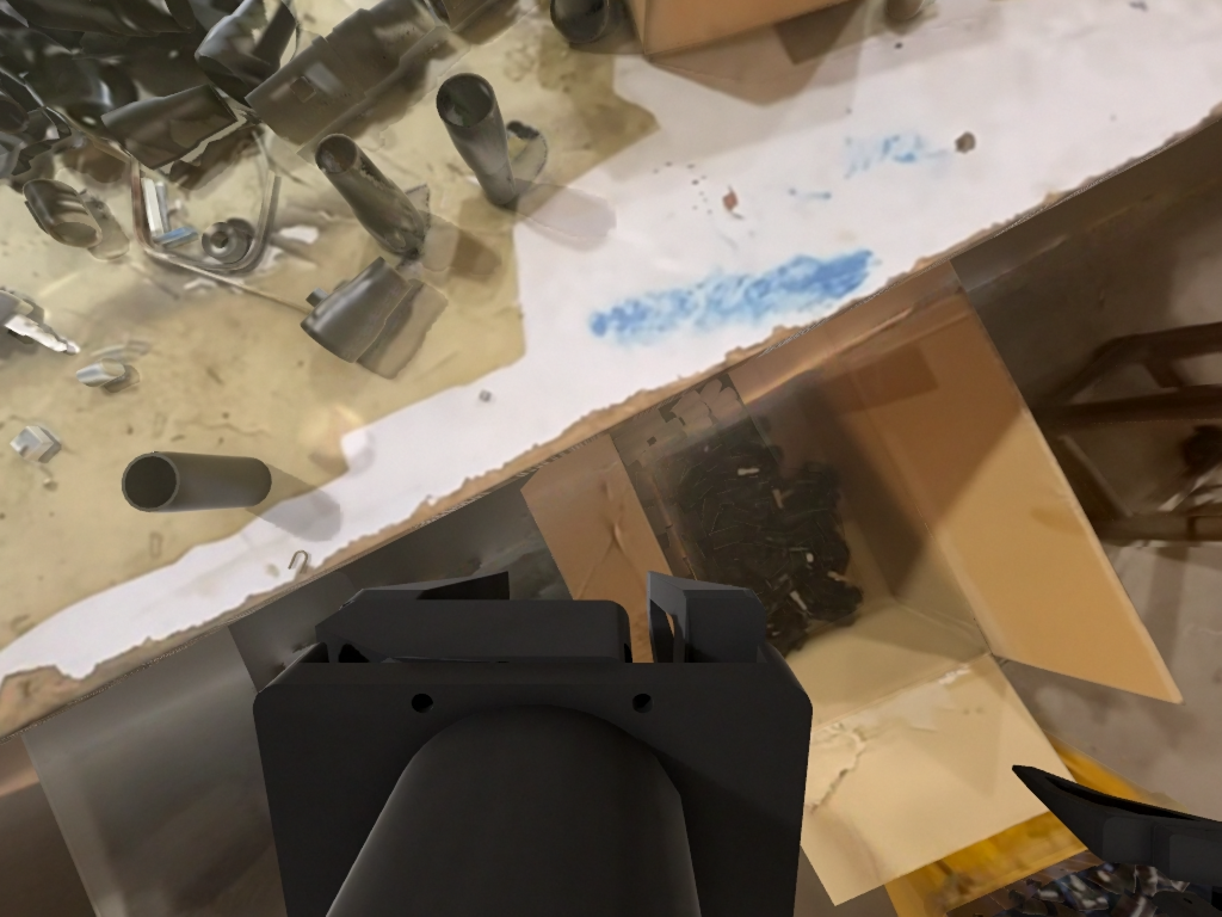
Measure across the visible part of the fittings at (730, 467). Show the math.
Actual size ~ 6.8 cm
Endpoints: (723, 444), (737, 488)
Size in the image = sqrt((737 - 723)**2 + (488 - 444)**2) = 46 px
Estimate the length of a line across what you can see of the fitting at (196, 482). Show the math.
Actual size ~ 2.3 cm
Endpoints: (196, 453), (196, 510)
Size in the image = 510 - 453 = 57 px
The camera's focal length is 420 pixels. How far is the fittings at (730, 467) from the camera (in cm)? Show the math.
Depth = focal length * actual size / size in the image = 420 * 6.8 / 46 = 62.1 cm
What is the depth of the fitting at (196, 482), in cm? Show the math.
Depth = focal length * actual size / size in the image = 420 * 2.3 / 57 = 16.9 cm
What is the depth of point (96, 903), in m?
0.392
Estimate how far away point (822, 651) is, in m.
0.580
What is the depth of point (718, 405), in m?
0.637
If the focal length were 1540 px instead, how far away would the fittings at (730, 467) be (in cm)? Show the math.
Depth = focal length * actual size / size in the image = 1540 * 6.8 / 46 = 227.7 cm
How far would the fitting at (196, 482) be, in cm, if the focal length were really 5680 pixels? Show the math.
Depth = focal length * actual size / size in the image = 5680 * 2.3 / 57 = 229.2 cm
